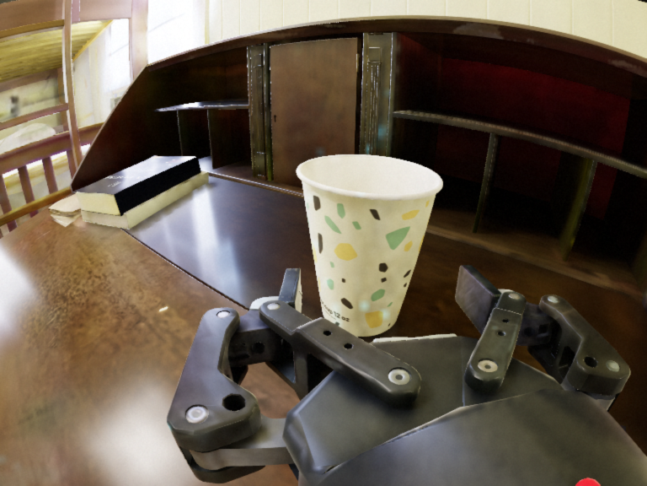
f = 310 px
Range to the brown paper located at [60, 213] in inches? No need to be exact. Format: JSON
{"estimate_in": 17}
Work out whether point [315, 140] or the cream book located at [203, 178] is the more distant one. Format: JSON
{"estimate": "cream book located at [203, 178]"}
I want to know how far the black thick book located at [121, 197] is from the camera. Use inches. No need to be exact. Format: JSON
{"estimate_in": 14}
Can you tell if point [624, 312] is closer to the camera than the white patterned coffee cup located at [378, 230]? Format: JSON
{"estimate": false}
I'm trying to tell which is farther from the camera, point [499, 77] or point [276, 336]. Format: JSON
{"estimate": "point [499, 77]"}
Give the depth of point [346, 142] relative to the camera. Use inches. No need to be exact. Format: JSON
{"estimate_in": 16}
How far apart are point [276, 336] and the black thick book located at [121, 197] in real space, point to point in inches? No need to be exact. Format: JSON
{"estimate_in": 14}
